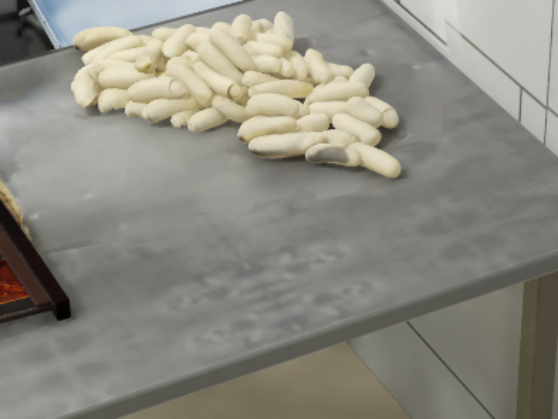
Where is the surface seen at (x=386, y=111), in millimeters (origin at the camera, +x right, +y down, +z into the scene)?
(153, -139, 2829)

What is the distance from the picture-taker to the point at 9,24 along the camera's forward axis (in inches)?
127.42

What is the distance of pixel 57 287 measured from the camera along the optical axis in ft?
8.191

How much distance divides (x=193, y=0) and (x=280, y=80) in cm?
37.4

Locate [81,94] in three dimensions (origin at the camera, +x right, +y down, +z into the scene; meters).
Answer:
(-0.282, -0.164, 2.855)

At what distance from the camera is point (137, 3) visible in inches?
124.90

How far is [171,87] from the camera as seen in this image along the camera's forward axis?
2.830 meters

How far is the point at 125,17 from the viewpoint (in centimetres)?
314.8

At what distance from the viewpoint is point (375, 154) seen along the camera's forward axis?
8.973 feet

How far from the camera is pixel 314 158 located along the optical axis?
9.016ft

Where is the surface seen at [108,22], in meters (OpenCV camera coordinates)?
(-0.267, -0.294, 3.139)

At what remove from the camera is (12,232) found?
8.518 feet

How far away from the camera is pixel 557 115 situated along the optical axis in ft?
9.065

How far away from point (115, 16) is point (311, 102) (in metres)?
0.452
